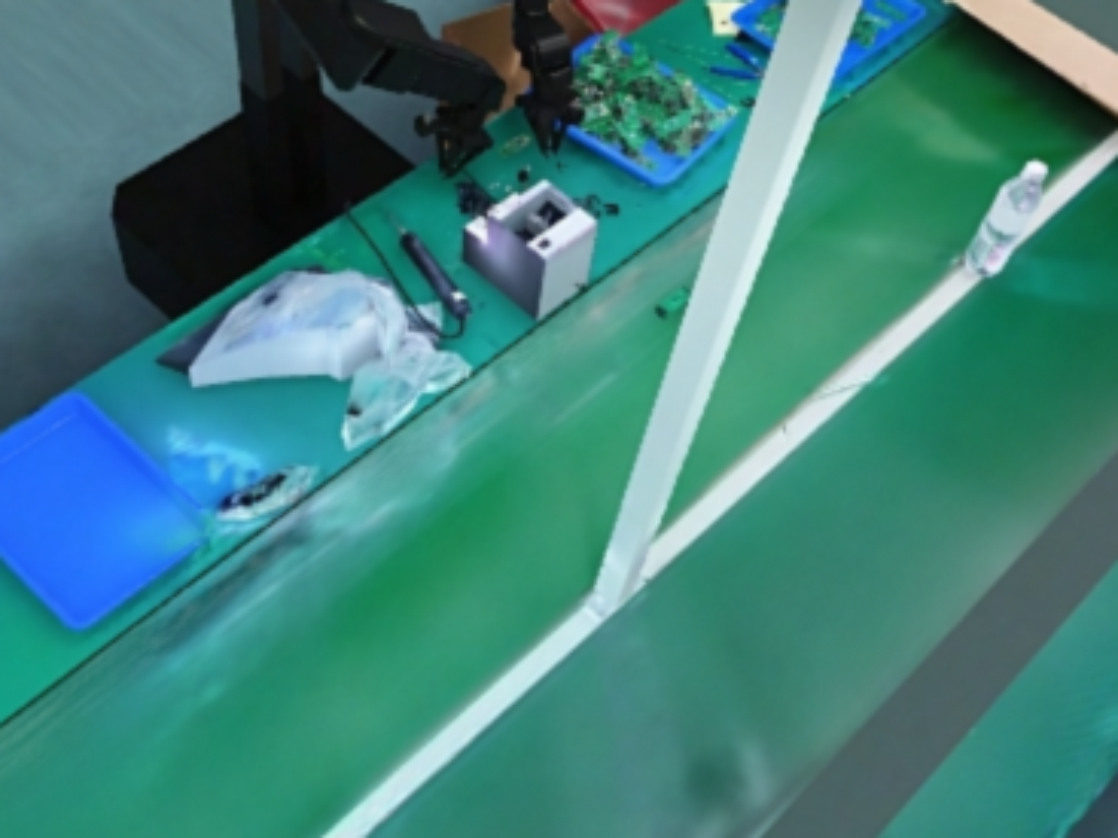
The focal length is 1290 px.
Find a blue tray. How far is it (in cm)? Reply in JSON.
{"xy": [80, 565], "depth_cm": 187.3}
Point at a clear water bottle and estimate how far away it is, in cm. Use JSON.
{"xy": [985, 254], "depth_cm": 227.7}
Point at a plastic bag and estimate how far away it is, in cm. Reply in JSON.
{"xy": [297, 309], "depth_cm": 200.0}
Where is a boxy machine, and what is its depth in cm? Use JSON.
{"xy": [525, 257], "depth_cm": 206.7}
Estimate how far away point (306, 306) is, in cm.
199.9
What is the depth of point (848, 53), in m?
2.547
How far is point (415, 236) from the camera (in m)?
2.195
